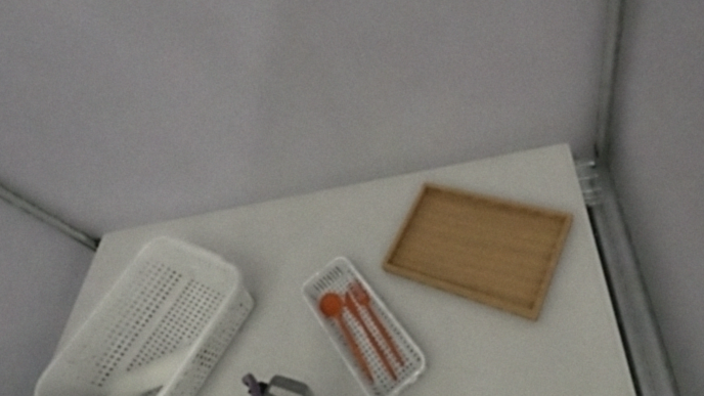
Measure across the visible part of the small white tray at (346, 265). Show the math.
Physical size: about 10.5 cm
Edge pixels: (336, 349), (387, 308)
Apparent size = sqrt((387 - 336)^2 + (349 - 308)^2) = 65 px
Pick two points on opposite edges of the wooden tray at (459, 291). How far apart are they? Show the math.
Physical size: about 27.6 cm
Edge pixels: (382, 266), (538, 317)
Apparent size = sqrt((538 - 382)^2 + (317 - 266)^2) = 164 px
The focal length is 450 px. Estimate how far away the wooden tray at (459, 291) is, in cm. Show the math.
Distance = focal length * physical size / apparent size = 450 * 27.6 / 164 = 75.7 cm
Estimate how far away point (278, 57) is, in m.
0.680
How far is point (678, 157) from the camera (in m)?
0.530
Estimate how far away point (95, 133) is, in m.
0.813
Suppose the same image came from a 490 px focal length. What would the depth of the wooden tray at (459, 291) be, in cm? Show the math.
Distance = focal length * physical size / apparent size = 490 * 27.6 / 164 = 82.5 cm
